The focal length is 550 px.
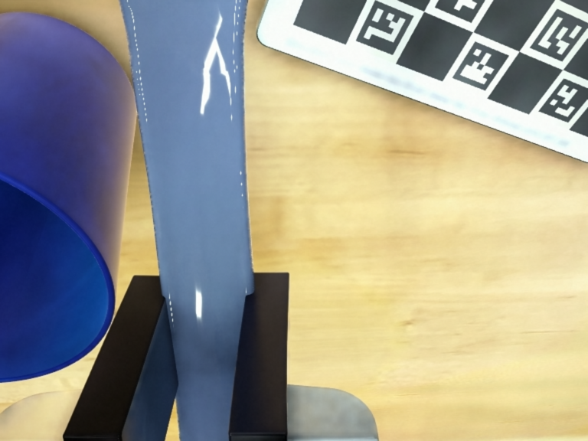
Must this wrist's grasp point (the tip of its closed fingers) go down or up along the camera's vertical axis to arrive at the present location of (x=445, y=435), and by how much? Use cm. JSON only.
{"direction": "down", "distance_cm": 13.7}

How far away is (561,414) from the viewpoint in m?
0.390

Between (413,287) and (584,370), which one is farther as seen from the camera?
(584,370)

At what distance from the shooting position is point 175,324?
0.316ft

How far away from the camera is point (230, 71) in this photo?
0.239 ft

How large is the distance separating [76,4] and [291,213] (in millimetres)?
120

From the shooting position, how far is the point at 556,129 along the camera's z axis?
0.221m

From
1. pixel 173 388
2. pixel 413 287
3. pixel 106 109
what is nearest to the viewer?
pixel 173 388

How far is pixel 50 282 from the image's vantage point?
0.181 metres

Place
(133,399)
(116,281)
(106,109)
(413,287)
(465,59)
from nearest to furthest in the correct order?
(133,399) < (116,281) < (106,109) < (465,59) < (413,287)

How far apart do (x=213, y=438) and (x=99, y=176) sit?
0.072 meters

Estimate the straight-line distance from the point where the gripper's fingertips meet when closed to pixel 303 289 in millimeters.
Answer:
183

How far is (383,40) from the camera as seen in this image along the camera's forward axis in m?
0.192

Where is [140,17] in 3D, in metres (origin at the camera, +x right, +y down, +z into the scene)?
(-0.020, -0.026, 0.070)

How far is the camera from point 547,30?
193mm

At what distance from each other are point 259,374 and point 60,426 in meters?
0.027

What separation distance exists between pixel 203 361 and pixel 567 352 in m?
0.305

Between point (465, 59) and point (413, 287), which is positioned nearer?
point (465, 59)

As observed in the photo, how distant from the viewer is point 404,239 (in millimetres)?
265

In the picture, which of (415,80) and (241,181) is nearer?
(241,181)

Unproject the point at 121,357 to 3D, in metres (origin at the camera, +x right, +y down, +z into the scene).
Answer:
(-0.025, 0.020, 0.080)

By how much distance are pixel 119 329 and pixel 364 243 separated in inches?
7.51

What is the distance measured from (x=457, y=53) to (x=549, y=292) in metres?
0.164

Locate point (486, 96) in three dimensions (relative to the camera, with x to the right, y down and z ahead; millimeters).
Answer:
(73, -47, 209)

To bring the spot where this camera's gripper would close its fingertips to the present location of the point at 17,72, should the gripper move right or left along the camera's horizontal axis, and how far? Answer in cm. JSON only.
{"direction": "left", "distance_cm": 5.8}

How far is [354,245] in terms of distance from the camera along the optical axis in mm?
266

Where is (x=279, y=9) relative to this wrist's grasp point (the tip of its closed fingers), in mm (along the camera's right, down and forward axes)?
(10, -88, 79)
